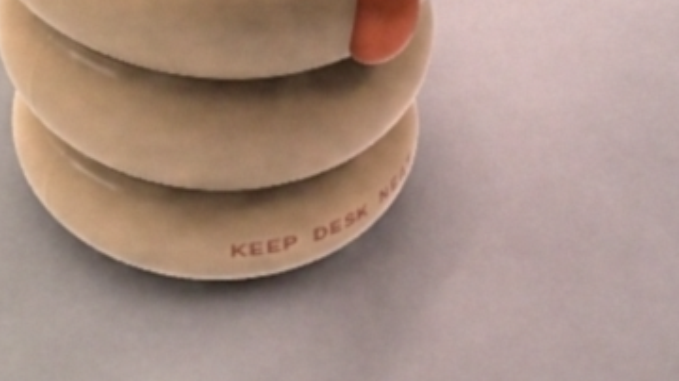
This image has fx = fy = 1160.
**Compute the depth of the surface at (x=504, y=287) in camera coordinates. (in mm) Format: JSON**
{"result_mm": 298}

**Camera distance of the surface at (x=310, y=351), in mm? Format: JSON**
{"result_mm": 279}

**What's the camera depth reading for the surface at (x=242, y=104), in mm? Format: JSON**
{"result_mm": 244}

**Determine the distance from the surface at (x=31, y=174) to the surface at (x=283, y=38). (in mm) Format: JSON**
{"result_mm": 88}

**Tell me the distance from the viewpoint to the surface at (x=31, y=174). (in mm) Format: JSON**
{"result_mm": 284}

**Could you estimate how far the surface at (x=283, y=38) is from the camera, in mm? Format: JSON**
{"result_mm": 228}

